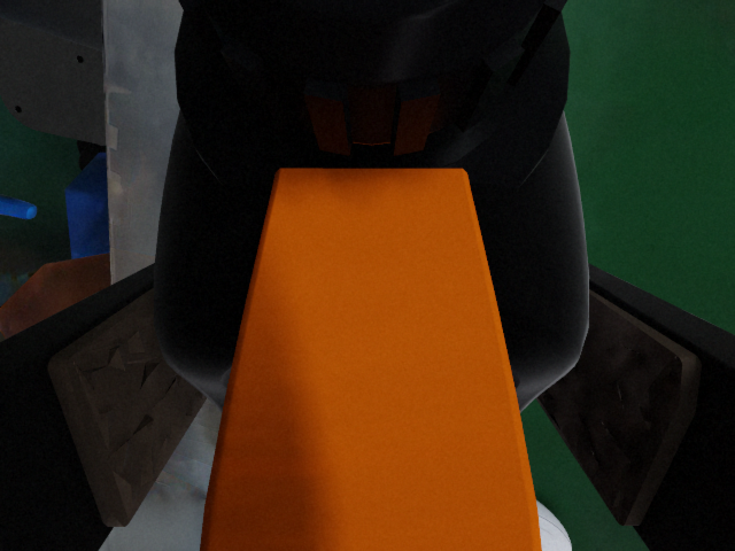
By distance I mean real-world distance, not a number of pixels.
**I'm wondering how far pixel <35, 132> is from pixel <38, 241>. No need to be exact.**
33 cm

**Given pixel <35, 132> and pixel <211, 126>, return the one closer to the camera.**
pixel <211, 126>

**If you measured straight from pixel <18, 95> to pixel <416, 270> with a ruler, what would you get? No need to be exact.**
103 cm

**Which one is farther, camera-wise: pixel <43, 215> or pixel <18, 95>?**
pixel <43, 215>

